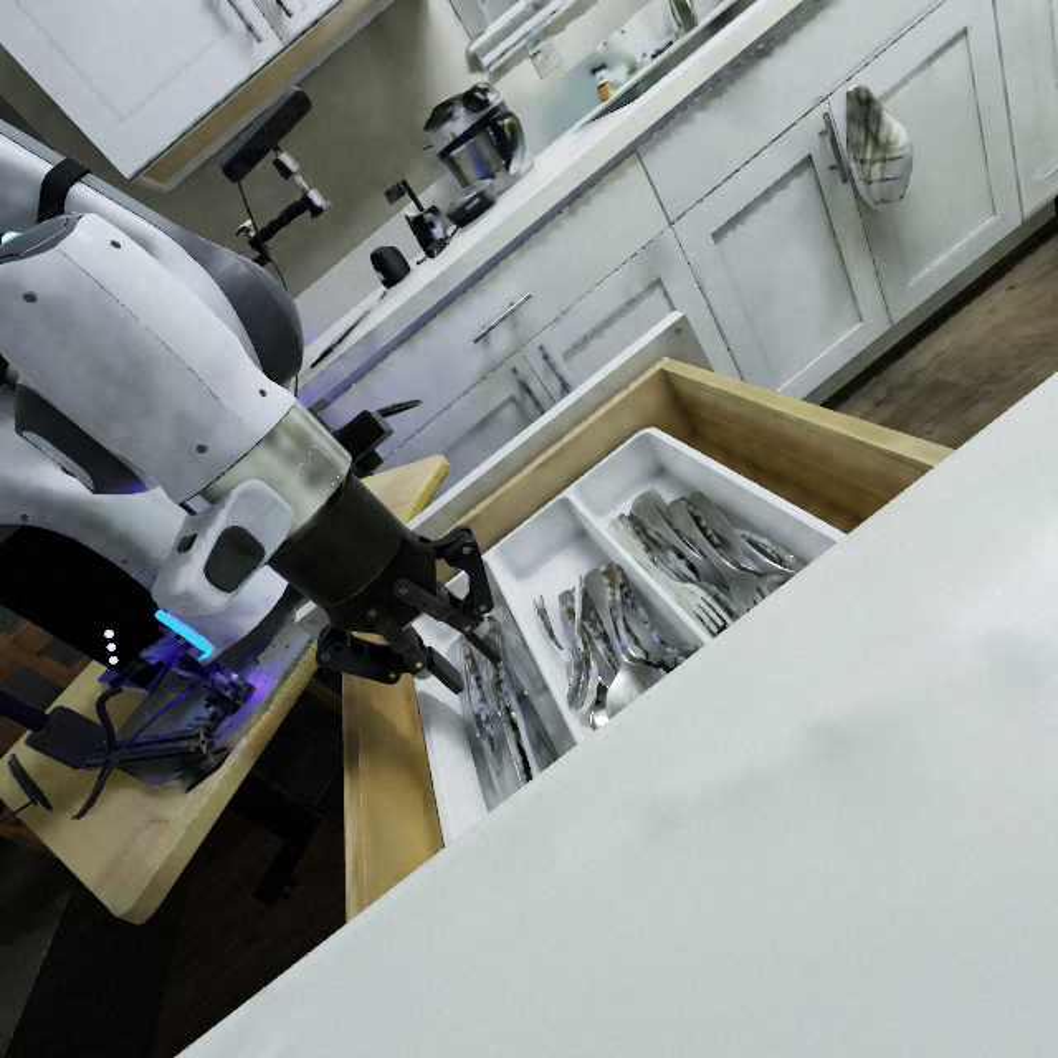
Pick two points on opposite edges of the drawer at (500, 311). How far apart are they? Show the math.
True span ≈ 15.6 cm
Edge pixels: (476, 282), (525, 342)
Apparent span = √((525 - 476)² + (342 - 282)²) = 77 px
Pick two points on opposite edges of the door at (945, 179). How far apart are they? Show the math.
True span ≈ 56.7 cm
Edge pixels: (902, 35), (971, 262)
Apparent span = √((971 - 902)² + (262 - 35)²) = 237 px
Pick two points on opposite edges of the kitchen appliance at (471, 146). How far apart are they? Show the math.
True span ≈ 20.9 cm
Edge pixels: (446, 166), (515, 114)
Apparent span = √((515 - 446)² + (166 - 114)²) = 86 px
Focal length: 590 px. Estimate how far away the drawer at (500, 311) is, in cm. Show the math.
Depth = focal length × true span / apparent span = 590 × 15.6 / 77 = 119.5 cm
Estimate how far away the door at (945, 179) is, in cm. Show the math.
Depth = focal length × true span / apparent span = 590 × 56.7 / 237 = 141.2 cm
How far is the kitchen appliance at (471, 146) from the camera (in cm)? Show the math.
Depth = focal length × true span / apparent span = 590 × 20.9 / 86 = 143.4 cm
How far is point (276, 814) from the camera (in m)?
1.457
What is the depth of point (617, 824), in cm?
15.5
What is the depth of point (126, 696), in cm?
100.3
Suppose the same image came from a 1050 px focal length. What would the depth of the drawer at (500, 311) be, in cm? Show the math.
Depth = focal length × true span / apparent span = 1050 × 15.6 / 77 = 212.7 cm
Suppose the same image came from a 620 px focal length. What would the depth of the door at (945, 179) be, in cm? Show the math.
Depth = focal length × true span / apparent span = 620 × 56.7 / 237 = 148.3 cm
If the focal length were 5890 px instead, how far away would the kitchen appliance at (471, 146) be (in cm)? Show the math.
Depth = focal length × true span / apparent span = 5890 × 20.9 / 86 = 1431.4 cm
